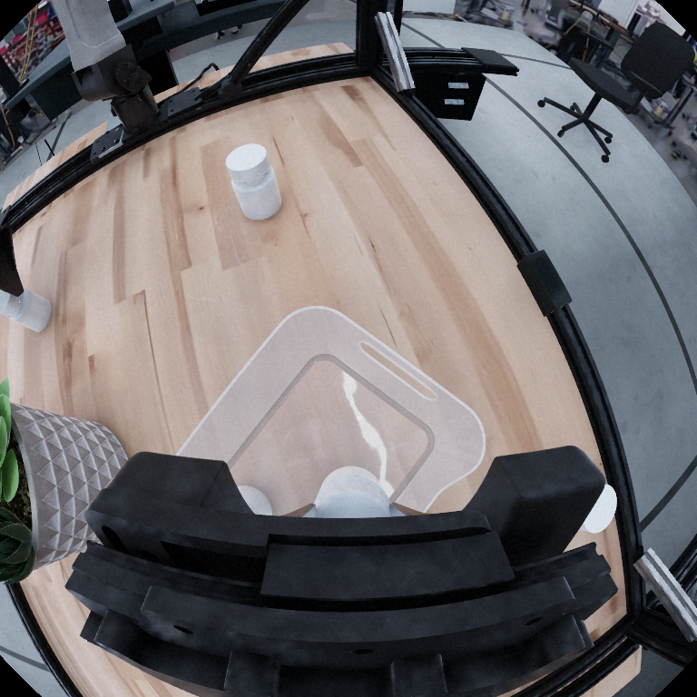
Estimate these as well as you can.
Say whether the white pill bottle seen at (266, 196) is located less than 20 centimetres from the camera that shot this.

no

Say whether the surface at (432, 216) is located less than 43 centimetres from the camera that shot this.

yes

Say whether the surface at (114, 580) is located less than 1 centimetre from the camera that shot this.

no

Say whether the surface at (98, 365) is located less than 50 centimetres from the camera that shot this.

yes

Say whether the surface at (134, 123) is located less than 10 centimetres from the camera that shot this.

no

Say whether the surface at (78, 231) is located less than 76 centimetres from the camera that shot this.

yes

